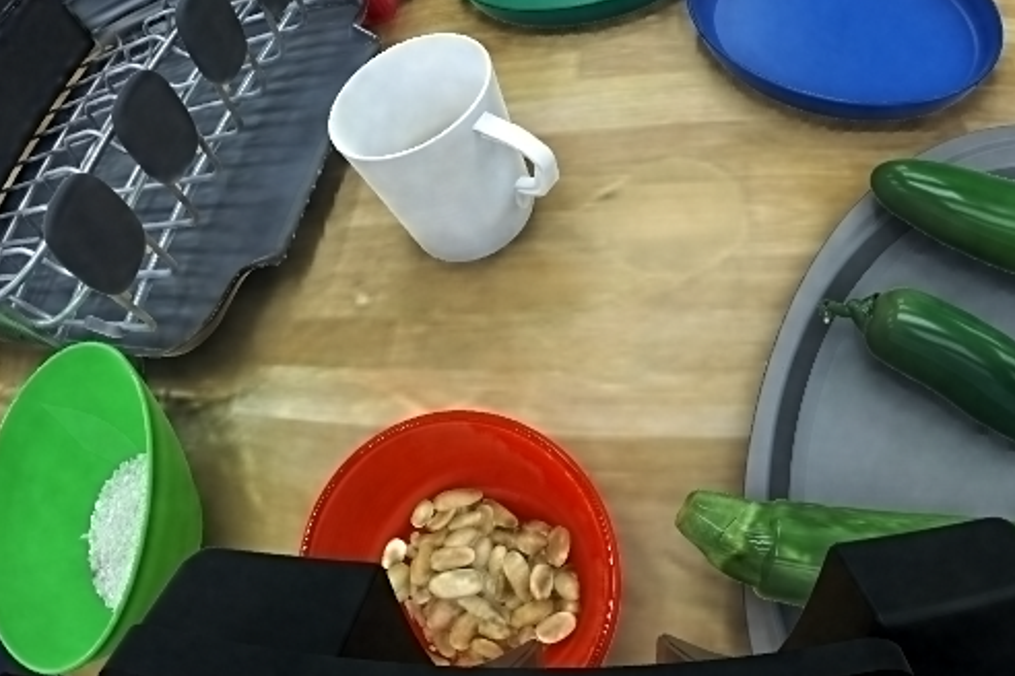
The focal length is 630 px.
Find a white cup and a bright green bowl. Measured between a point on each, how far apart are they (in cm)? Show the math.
White cup: at (388, 120), depth ≈ 27.9 cm
Bright green bowl: at (15, 526), depth ≈ 22.6 cm
Gap across the image ≈ 29.4 cm
Depth gap = 27.9 - 22.6 = 5.3 cm
Total distance = √(gap across the image² + depth gap²) = √(29.4² + 5.3²) = 29.9 cm
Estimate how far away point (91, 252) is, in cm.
20.1
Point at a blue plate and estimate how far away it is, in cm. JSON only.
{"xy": [861, 11], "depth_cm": 32.4}
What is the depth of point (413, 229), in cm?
27.6
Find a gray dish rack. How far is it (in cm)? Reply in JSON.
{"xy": [126, 238], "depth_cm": 22.1}
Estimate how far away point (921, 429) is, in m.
0.216
